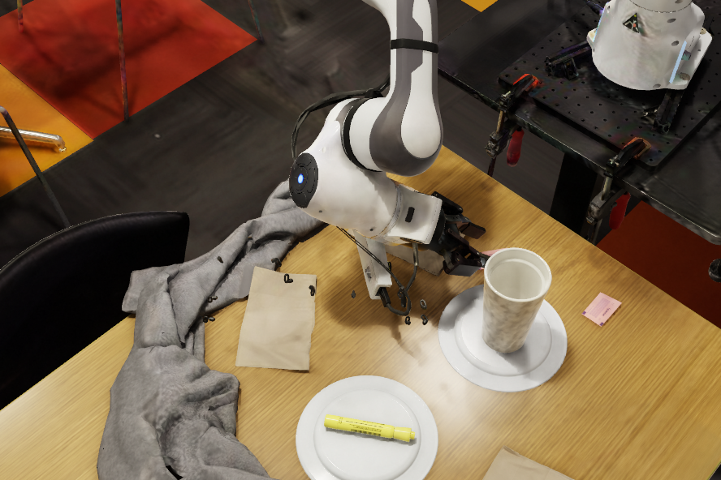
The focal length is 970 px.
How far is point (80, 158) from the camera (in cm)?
262.5
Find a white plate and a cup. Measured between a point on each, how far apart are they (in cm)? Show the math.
White plate: pixel (359, 469), depth ≈ 125.5 cm
Cup: pixel (509, 280), depth ≈ 135.7 cm
Gap across the image ≈ 31.3 cm
Depth gap = 135.7 − 125.5 = 10.2 cm
Straight-line distance = √(gap across the image² + depth gap²) = √(31.3² + 10.2²) = 32.9 cm
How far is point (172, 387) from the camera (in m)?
1.25
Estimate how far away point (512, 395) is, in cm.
135.3
